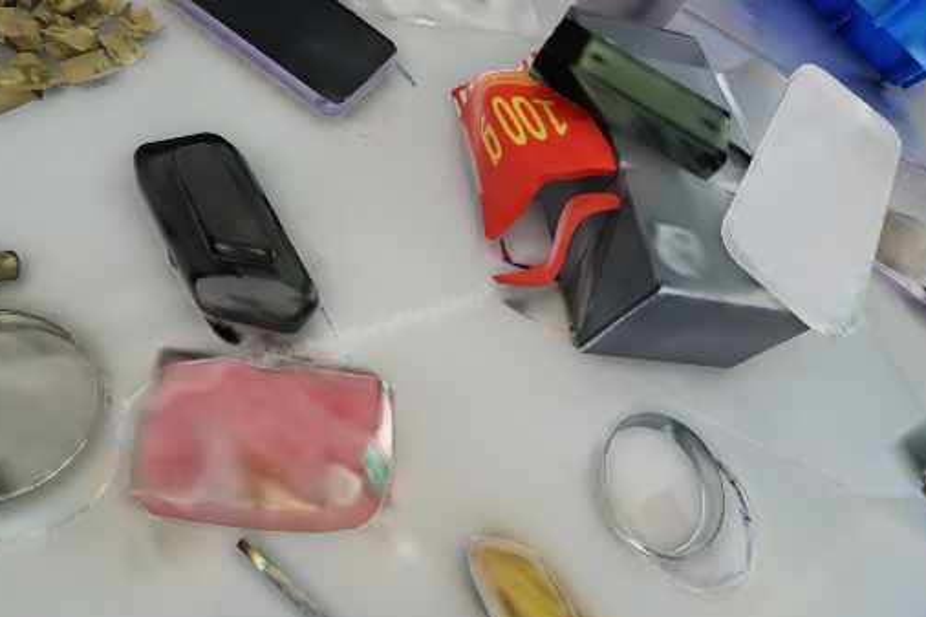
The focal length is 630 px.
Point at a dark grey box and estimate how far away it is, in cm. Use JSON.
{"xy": [663, 306], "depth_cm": 31.3}
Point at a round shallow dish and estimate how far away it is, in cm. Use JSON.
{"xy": [6, 429], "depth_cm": 25.0}
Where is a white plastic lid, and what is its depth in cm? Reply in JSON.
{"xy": [833, 165], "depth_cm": 38.0}
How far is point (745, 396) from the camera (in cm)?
40.0
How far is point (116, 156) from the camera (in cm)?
31.7
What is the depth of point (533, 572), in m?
0.295
